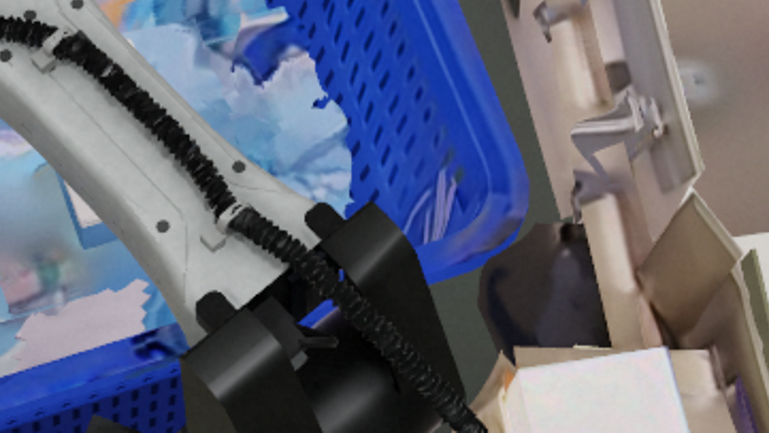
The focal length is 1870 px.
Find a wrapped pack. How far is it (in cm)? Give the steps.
Position in the image: (269, 82)
Edge pixels: (256, 12), (288, 116)
Apparent size = √((288 - 256)² + (116 - 12)²) = 109 px
Actual size ≈ 9.7 cm
Distance from the camera = focal length · actual size / apparent size = 1870 · 9.7 / 109 = 166.4 cm
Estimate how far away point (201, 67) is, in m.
1.62
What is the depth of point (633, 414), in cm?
104.7
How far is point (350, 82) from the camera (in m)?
1.58
